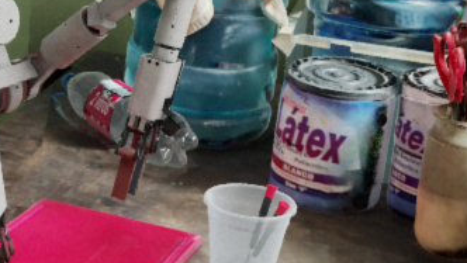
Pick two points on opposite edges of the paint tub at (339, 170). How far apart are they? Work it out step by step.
Actual size ≈ 16.7 cm
Edges: (274, 140), (386, 158)
Apparent size = √((386 − 274)² + (158 − 140)²) = 113 px
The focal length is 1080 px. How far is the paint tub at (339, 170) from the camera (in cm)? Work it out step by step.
Distance = focal length × actual size / apparent size = 1080 × 16.7 / 113 = 159.6 cm
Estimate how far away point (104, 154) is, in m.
1.775
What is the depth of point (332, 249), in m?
1.497
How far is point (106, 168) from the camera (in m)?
1.721
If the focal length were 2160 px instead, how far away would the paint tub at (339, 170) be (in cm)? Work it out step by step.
Distance = focal length × actual size / apparent size = 2160 × 16.7 / 113 = 319.2 cm
